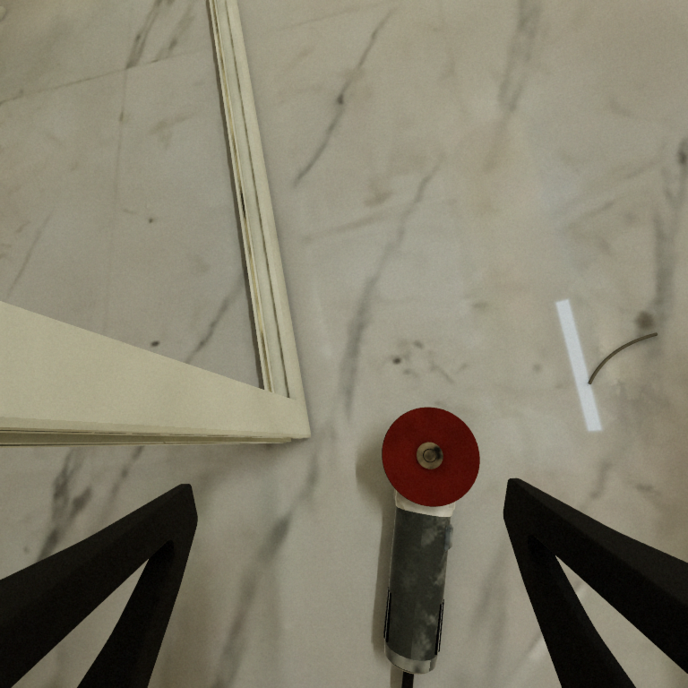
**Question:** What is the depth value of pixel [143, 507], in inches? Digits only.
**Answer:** 3.6

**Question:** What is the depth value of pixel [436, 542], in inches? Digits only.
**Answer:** 16.1

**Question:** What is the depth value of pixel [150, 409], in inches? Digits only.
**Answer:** 8.1

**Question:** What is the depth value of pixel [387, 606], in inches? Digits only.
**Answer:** 16.5

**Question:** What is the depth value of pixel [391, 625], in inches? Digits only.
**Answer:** 16.0

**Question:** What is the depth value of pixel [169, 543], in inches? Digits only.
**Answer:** 3.9

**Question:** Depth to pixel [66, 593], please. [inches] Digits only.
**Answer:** 2.5

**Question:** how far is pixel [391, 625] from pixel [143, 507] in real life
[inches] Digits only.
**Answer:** 16.4

